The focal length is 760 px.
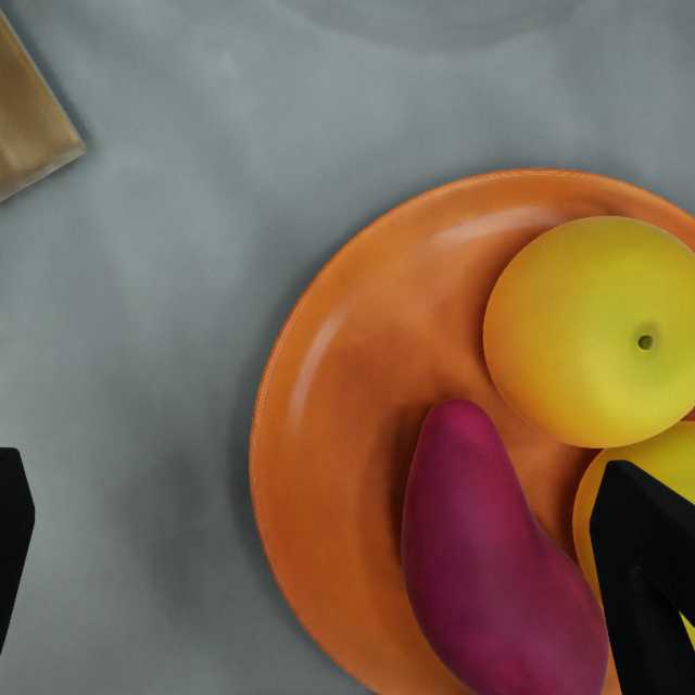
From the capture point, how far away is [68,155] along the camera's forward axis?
0.238m

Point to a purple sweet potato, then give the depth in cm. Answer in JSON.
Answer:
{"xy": [541, 637], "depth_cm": 22.5}

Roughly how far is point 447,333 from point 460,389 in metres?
0.021

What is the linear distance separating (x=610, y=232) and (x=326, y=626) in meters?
0.160

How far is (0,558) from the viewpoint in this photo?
101 millimetres

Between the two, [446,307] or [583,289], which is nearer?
[583,289]

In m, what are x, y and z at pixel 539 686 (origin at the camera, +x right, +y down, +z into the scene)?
(0.058, 0.103, 0.230)

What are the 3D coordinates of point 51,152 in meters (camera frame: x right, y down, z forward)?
(-0.090, -0.059, 0.230)

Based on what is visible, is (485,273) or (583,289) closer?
(583,289)

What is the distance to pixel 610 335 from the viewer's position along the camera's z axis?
219mm

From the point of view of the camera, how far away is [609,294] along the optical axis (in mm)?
220

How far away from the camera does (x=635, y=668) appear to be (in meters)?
0.098

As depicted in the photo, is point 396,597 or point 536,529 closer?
point 536,529

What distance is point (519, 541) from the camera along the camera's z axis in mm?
230

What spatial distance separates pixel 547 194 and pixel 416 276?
5.3cm

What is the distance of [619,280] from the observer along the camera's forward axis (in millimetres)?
220

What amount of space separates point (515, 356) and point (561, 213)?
67 mm

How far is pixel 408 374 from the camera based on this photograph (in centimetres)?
27.3
